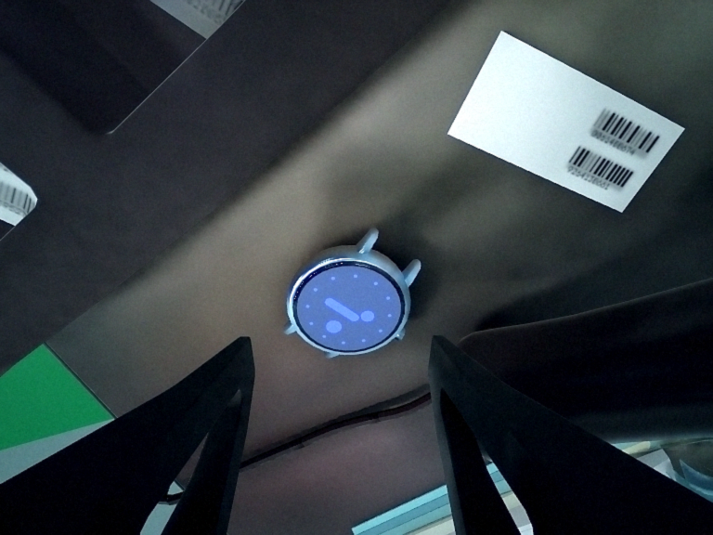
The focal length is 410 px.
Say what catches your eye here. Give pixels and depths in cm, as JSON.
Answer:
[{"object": "white label", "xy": [610, 154], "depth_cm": 11.8}, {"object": "black cable", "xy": [278, 450], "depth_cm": 17.5}]

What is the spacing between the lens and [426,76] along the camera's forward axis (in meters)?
0.108

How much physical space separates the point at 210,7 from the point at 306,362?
0.117 m

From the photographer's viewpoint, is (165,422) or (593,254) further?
(593,254)

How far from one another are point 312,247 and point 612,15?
0.101 m

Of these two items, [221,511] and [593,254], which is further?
[593,254]

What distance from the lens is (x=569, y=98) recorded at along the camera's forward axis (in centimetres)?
10.9

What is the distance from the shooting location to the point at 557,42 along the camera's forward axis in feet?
0.345

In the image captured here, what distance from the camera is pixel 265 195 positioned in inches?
4.87

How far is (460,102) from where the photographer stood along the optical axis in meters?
0.112

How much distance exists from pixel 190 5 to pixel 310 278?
0.073m

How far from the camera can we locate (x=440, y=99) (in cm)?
11.1

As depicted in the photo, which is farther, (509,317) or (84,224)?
(509,317)

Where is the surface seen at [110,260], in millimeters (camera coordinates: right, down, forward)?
(-50, -1, 83)

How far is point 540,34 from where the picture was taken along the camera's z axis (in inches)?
4.10

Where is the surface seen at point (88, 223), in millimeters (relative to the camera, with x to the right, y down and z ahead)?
(-52, -8, 79)

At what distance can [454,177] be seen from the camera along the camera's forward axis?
0.123 metres
